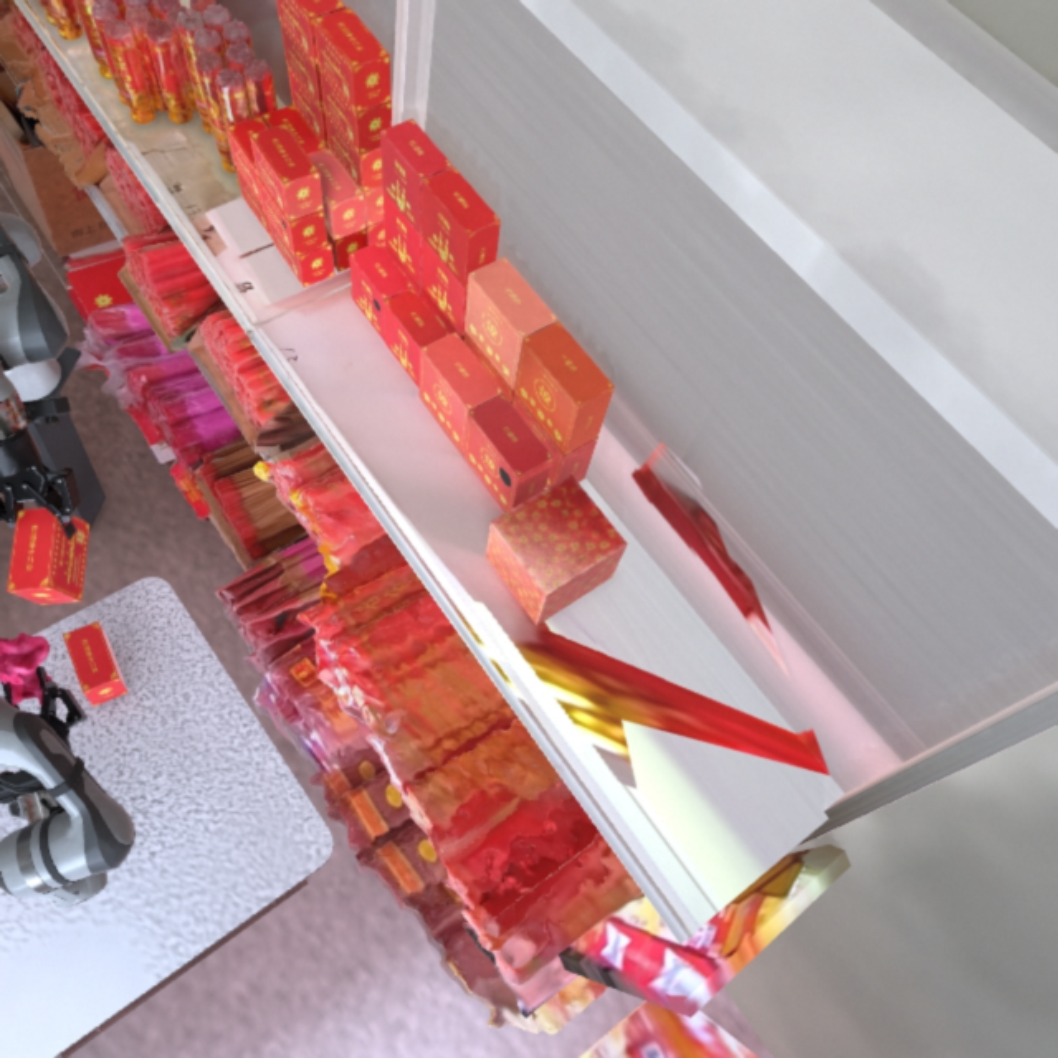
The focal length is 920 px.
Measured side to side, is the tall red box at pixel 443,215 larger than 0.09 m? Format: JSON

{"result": true}

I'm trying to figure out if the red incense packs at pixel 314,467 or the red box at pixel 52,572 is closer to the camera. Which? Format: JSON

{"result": "red box"}

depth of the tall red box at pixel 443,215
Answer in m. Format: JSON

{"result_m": 1.33}

